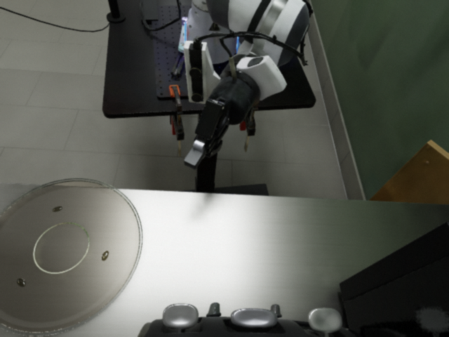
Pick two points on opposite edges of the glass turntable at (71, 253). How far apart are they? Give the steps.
Real size ≈ 26.0 cm
Endpoints: (71, 178), (71, 329)
Size in the image = 329 - 178 = 151 px
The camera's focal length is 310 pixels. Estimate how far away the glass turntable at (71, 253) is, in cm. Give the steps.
Distance = focal length * real size / size in the image = 310 * 26.0 / 151 = 53.4 cm
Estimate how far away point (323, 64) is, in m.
2.083
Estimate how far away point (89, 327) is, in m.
0.457
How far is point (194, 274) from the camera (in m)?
0.512
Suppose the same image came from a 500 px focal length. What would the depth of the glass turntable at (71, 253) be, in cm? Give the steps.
Distance = focal length * real size / size in the image = 500 * 26.0 / 151 = 86.1 cm
